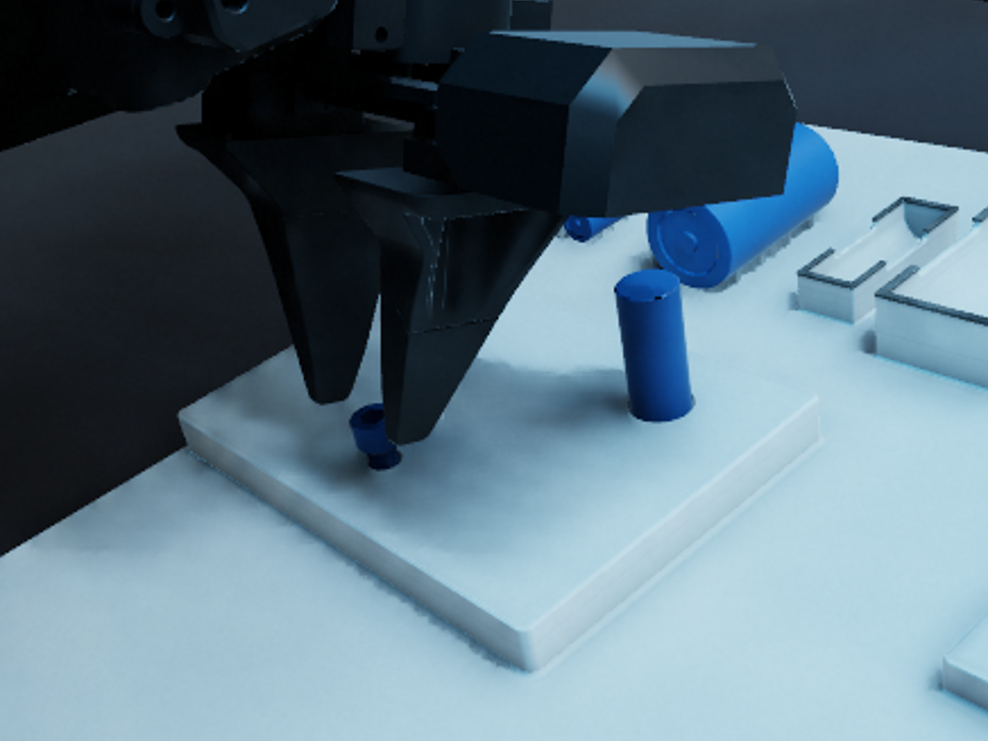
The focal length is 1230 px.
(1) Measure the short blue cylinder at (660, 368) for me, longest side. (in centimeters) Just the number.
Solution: 3.9
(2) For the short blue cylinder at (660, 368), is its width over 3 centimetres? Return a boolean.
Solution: False
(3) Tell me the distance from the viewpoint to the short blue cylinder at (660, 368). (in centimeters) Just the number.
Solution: 30.2
